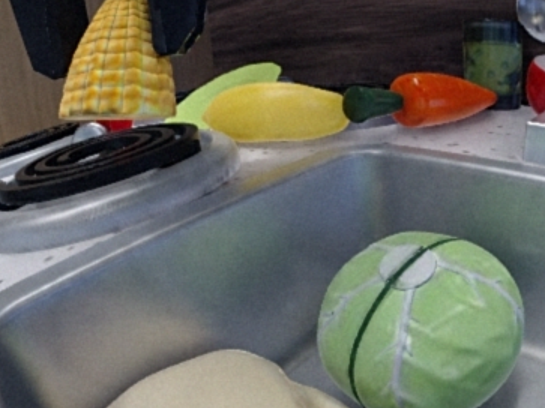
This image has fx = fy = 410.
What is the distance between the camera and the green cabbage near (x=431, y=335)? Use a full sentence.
From where the picture was taken, the green cabbage near (x=431, y=335) is about 8.9cm away.
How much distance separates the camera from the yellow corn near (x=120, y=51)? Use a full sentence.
In camera coordinates, the yellow corn near (x=120, y=51) has a depth of 10.3cm.
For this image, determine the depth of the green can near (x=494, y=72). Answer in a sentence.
The distance between the camera and the green can near (x=494, y=72) comes out to 24.7cm.
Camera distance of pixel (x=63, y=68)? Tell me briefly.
The z-distance from the camera to pixel (x=63, y=68) is 10.7cm.
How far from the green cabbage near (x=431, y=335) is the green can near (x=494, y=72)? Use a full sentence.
The actual distance between the green can near (x=494, y=72) and the green cabbage near (x=431, y=335) is close to 23.0cm.
